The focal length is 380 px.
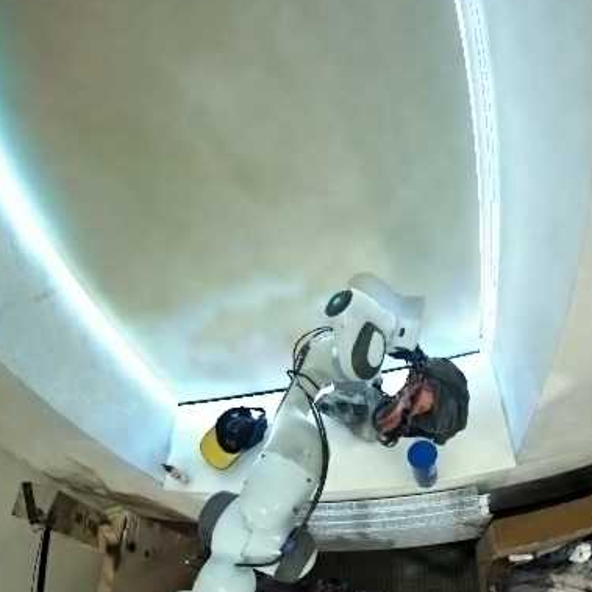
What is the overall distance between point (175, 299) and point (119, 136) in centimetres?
47.9

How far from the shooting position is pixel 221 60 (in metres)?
0.666

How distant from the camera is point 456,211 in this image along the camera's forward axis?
33.94 inches

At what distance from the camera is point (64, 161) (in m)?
0.810

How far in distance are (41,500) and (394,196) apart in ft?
5.273

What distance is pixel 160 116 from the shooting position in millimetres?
746

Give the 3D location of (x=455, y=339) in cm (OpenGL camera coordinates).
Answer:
(51.5, -14.2, -116.3)

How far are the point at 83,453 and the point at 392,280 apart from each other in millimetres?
1204

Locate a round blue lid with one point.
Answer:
(424,460)

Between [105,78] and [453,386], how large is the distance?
109.9 centimetres

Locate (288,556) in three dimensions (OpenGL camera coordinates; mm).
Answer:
(-21, -416, -515)

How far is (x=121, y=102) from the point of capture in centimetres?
72.1

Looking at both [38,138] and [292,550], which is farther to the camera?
[38,138]

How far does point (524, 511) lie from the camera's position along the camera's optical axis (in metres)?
1.380

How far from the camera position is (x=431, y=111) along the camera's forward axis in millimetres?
709

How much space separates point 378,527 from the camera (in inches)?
43.18

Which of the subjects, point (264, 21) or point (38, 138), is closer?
point (264, 21)

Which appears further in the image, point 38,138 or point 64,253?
point 64,253
